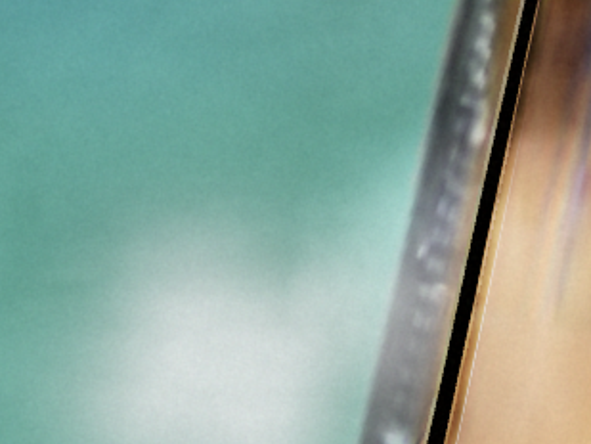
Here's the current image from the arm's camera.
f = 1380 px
The distance from the camera to point (x=341, y=402) comes out to 19.0 centimetres.
The distance from point (x=318, y=92) to point (x=373, y=423) is 4.6 centimetres.
Measured from the camera, point (x=318, y=92) is 19.1 centimetres away.
The camera sees point (x=190, y=87) at a depth of 19.3 centimetres.
